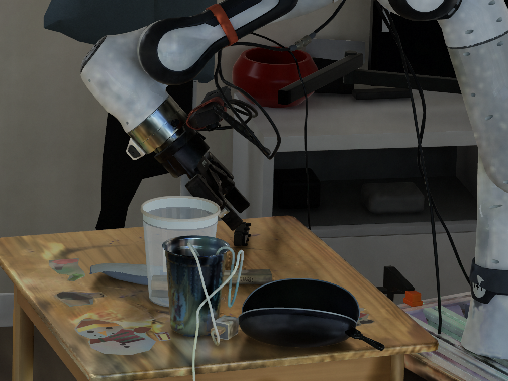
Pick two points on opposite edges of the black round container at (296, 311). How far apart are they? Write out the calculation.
Real size: about 16.6 cm
Opposite edges: (241, 310), (359, 314)
Size in the image = sqrt((359 - 241)^2 + (314 - 310)^2) = 118 px
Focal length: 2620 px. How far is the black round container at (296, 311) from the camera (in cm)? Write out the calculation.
Distance from the camera = focal length * real size / size in the image = 2620 * 16.6 / 118 = 368.6 cm
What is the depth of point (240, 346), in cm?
360.7
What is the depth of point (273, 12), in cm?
393.1
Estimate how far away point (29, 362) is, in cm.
401.6
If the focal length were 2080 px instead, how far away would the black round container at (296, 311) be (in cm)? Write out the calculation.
Distance from the camera = focal length * real size / size in the image = 2080 * 16.6 / 118 = 292.6 cm
